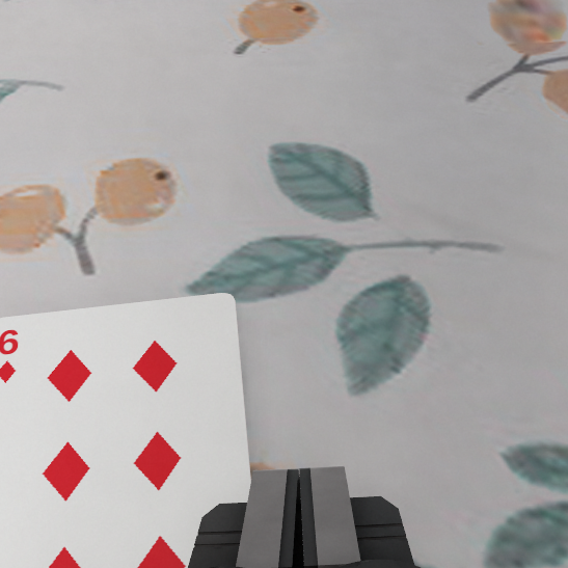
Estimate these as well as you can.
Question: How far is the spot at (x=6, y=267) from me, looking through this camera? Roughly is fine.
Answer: About 26 cm from the camera.

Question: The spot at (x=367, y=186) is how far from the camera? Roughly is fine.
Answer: 27 cm.

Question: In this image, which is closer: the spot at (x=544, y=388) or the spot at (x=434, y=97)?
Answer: The spot at (x=544, y=388), by the look of it.

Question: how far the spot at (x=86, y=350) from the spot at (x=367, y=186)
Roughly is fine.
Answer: My estimate is 8 cm.

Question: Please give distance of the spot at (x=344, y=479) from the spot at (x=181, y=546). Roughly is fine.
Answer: About 7 cm, straight-line.

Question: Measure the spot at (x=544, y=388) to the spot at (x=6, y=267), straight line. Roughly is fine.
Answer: Approximately 13 cm.

